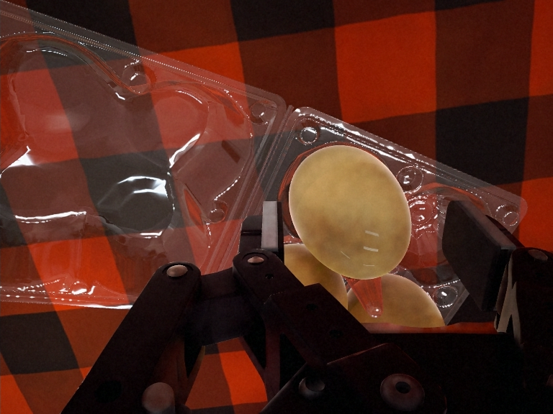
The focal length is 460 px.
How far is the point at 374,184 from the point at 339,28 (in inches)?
2.74

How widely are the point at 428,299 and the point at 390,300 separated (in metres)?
0.019

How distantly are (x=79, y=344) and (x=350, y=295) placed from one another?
152mm

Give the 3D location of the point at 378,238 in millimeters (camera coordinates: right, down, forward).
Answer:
(34, 11, 154)

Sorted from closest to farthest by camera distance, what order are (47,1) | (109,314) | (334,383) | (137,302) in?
(334,383) → (137,302) → (47,1) → (109,314)

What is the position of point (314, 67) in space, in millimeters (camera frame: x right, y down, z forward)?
(16, -59, 193)

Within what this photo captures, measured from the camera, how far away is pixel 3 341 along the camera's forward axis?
25.1 centimetres

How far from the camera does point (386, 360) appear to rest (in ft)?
0.252

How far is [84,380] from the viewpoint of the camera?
0.081 m

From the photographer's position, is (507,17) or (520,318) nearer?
(520,318)

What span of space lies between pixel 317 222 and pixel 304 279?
2.6 centimetres

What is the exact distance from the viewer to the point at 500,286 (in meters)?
0.128

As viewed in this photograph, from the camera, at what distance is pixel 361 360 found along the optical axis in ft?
0.252

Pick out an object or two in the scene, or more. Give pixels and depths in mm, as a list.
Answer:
- egg (329, 200): 162 mm

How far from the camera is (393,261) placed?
159 millimetres

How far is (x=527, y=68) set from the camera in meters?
0.194

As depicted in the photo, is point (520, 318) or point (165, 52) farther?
point (165, 52)

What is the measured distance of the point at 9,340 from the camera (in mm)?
251
